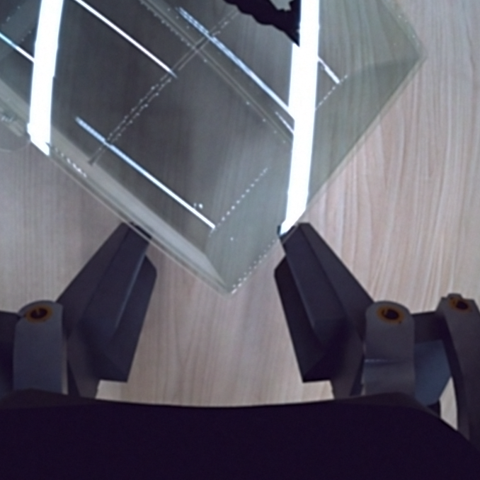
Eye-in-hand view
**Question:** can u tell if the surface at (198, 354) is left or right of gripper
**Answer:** Left

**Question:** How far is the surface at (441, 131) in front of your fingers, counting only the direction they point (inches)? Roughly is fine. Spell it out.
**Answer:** Five inches

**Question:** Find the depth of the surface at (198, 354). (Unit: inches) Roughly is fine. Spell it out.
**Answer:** Eight inches

